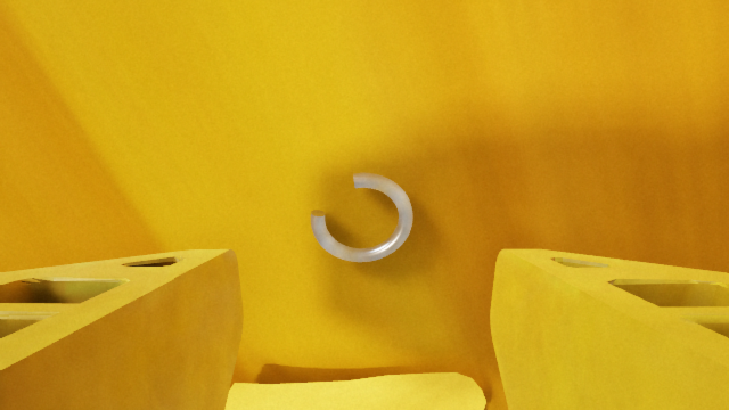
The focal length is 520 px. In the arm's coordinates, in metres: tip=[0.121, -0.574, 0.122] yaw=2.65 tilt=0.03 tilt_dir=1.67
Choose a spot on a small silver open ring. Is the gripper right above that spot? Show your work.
Small silver open ring: pixel (375, 253)
Where the gripper would land: (361, 199)
Gap right in the picture ~ 0.002 m
Gap up in the picture ~ -0.010 m
Picture right, in the arm's axes = (cos(yaw), sin(yaw)) = (cos(2.65), sin(2.65)) = (-0.882, 0.472)
Picture up, in the arm's axes = (-sin(yaw), cos(yaw)) = (-0.472, -0.882)
Move = gap right * picture right + gap up * picture up = 0.002 * (-0.882, 0.472) + (-0.010) * (-0.472, -0.882) = (0.003, 0.010) m
New position = tip + move = (0.121, -0.574) + (0.003, 0.010) = (0.124, -0.564) m
Distance to move = sqrt(0.003**2 + 0.010**2) = 0.010 m
Lined up (within 0.02 m)? 0.010 < 0.02, so yes
